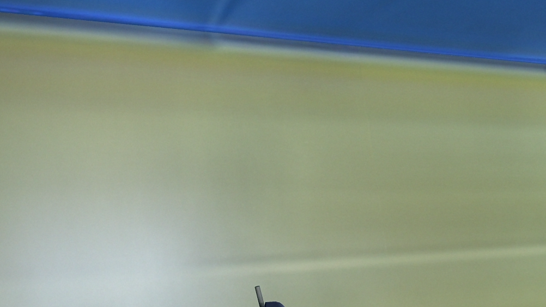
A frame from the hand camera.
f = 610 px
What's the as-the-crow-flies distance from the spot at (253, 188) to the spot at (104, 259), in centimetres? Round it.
6 cm
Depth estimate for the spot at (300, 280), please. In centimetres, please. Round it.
23 cm
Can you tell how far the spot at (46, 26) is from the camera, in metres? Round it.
0.22 m
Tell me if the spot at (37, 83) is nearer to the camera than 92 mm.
No
